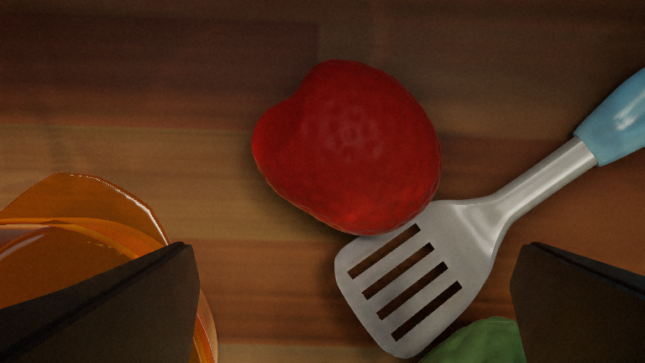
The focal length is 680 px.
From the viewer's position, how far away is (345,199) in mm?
152

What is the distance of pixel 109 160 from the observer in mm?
186

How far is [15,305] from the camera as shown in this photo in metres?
0.065

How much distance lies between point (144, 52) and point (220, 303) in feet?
0.236

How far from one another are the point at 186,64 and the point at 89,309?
5.09 inches

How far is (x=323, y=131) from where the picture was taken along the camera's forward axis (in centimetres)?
14.8

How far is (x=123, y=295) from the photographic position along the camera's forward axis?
7.4 cm

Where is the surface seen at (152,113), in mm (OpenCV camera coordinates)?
(-46, -19, 186)

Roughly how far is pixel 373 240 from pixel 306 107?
4.3 cm

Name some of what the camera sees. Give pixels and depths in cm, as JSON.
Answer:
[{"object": "red fruit", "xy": [352, 168], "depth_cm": 14.8}, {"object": "spatula", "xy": [470, 243], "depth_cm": 18.3}]

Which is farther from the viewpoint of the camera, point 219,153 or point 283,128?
point 219,153

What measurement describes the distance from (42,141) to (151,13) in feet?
0.150

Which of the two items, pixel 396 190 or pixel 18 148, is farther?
pixel 18 148

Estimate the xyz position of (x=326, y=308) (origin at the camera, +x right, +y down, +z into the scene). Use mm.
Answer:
(1, 35, 189)

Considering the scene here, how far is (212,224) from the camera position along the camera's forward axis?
0.187 metres

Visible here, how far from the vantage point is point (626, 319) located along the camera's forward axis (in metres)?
0.073

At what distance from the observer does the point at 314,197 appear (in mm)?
153
